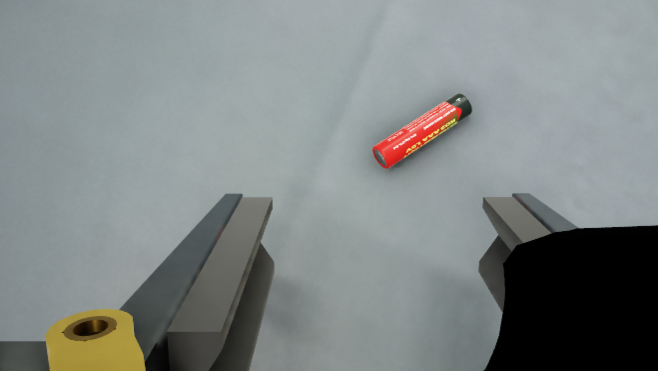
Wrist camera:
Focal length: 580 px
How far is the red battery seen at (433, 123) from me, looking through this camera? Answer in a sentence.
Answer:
The red battery seen at (433, 123) sits about 228 mm away.
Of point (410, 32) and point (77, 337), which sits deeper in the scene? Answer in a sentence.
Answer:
That would be point (410, 32).
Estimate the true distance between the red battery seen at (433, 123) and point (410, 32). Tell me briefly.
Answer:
Looks like 51 mm.
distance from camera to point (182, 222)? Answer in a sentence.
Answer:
Its depth is about 221 mm.
